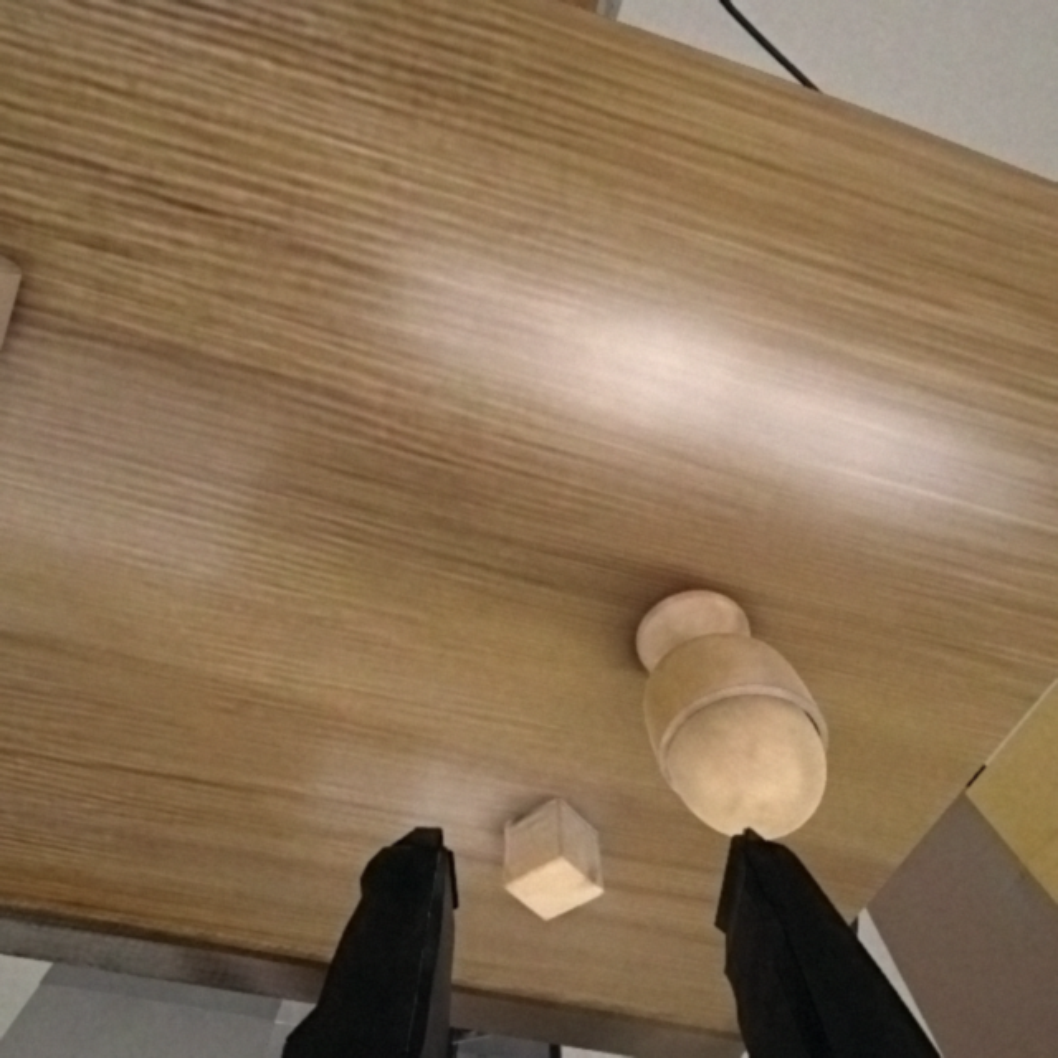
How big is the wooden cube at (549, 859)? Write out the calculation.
True size: about 4.7 cm
Endpoints: (502, 881), (598, 837)
Size in the image = sqrt((598 - 502)^2 + (881 - 837)^2) = 106 px
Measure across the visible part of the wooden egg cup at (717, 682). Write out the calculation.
True size: about 4.4 cm
Endpoints: (643, 703), (788, 663)
Size in the image = sqrt((788 - 643)^2 + (703 - 663)^2) = 150 px
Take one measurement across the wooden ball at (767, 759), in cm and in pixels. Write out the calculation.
True size: about 4.0 cm
Endpoints: (683, 801), (818, 734)
Size in the image = sqrt((818 - 683)^2 + (801 - 734)^2) = 151 px
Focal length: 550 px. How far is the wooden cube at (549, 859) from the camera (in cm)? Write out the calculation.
Depth = focal length * true size / size in the image = 550 * 4.7 / 106 = 24.4 cm
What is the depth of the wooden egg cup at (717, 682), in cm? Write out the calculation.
Depth = focal length * true size / size in the image = 550 * 4.4 / 150 = 16.1 cm
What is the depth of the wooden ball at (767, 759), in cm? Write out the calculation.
Depth = focal length * true size / size in the image = 550 * 4.0 / 151 = 14.6 cm
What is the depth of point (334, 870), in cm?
26.6
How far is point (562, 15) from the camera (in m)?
0.13
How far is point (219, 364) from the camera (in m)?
0.17
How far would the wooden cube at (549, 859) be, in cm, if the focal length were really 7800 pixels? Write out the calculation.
Depth = focal length * true size / size in the image = 7800 * 4.7 / 106 = 345.8 cm
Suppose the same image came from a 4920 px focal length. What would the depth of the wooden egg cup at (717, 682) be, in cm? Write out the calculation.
Depth = focal length * true size / size in the image = 4920 * 4.4 / 150 = 144.3 cm
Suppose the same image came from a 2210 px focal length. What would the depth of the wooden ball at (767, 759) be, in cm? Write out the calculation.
Depth = focal length * true size / size in the image = 2210 * 4.0 / 151 = 58.5 cm
